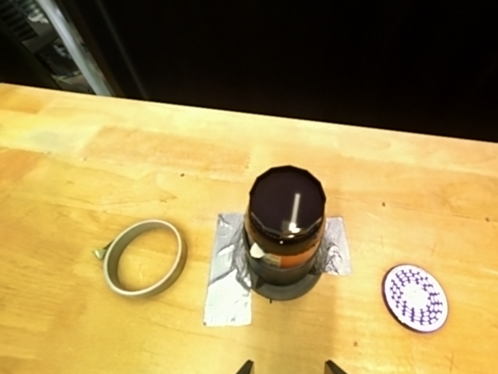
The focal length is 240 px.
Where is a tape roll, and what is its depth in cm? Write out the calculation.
Position in the image: (131, 232)
Endpoints: (125, 229), (165, 290)
Span in the image = √((165 − 125)² + (290 − 229)²) = 73 px
Actual span ≈ 8.6 cm
Depth = focal length × actual span ÷ span in the image = 240 × 8.6 ÷ 73 = 28.3 cm
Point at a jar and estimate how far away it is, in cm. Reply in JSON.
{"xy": [289, 231], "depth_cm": 17.1}
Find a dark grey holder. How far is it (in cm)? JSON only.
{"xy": [270, 280], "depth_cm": 25.5}
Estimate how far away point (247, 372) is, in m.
0.084
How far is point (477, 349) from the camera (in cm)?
24.0
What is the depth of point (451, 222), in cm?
32.1
